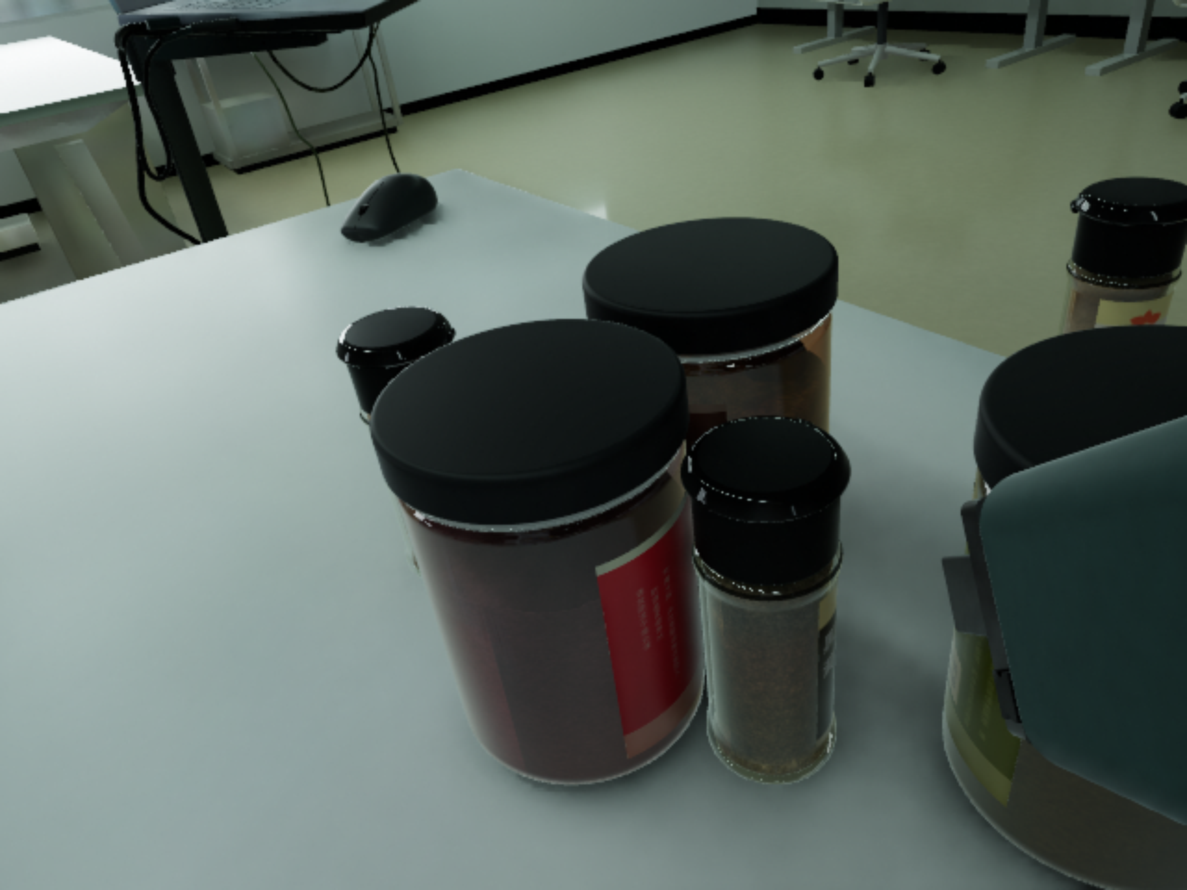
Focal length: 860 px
What is the longest measurement of the black computer mouse at (x=388, y=206)?
9.2 centimeters

